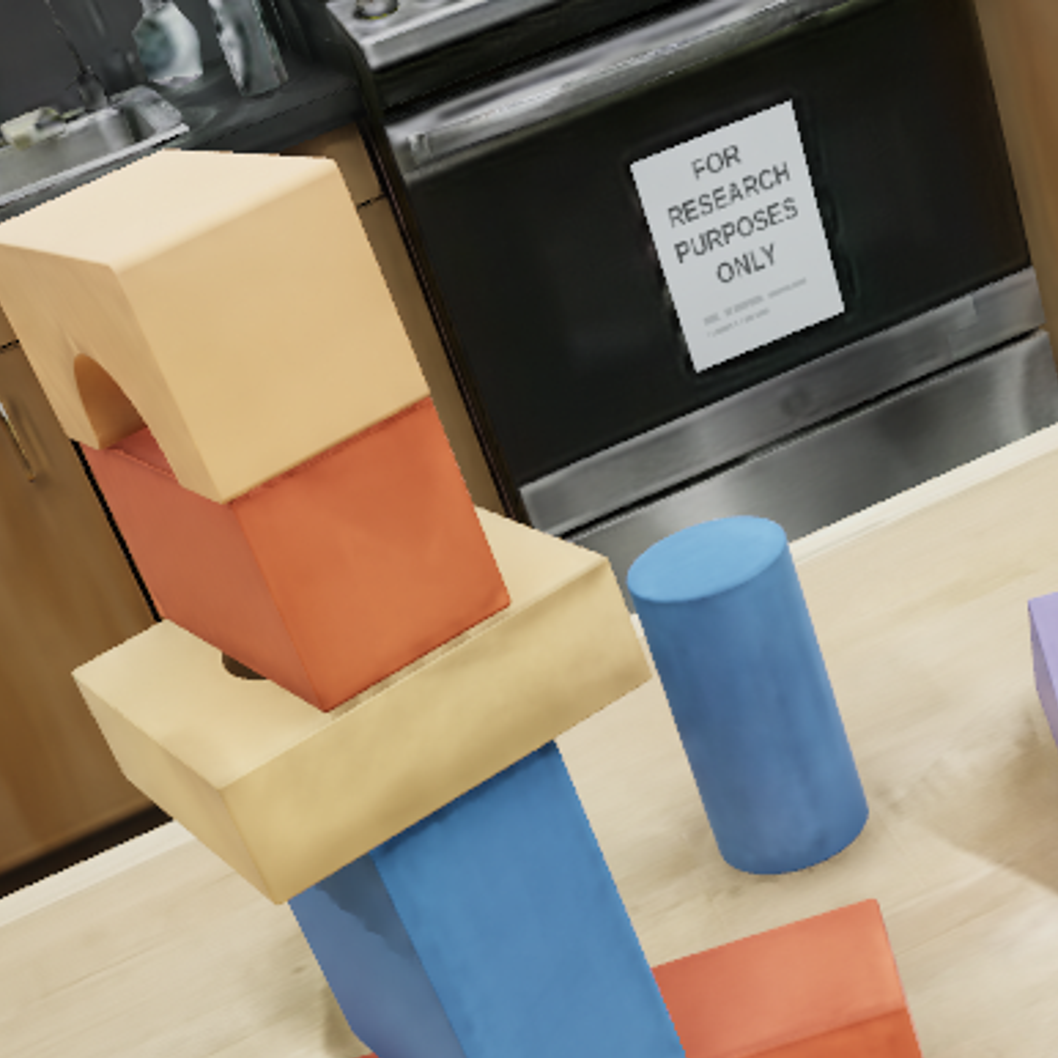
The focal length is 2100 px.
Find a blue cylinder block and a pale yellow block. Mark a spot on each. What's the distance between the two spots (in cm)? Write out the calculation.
Blue cylinder block: at (752, 777), depth ≈ 48.8 cm
Pale yellow block: at (371, 779), depth ≈ 33.0 cm
Offset across the image ≈ 6.4 cm
Depth offset = 48.8 − 33.0 = 15.8 cm
Distance = √(offset across the image² + depth offset²) = √(6.4² + 15.8²) = 17.0 cm
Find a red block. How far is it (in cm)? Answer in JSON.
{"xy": [322, 582], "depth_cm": 32.0}
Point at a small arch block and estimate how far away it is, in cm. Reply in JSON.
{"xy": [113, 300], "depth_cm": 29.9}
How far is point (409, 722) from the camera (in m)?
0.332
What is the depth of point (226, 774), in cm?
32.0
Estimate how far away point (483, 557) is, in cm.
33.5
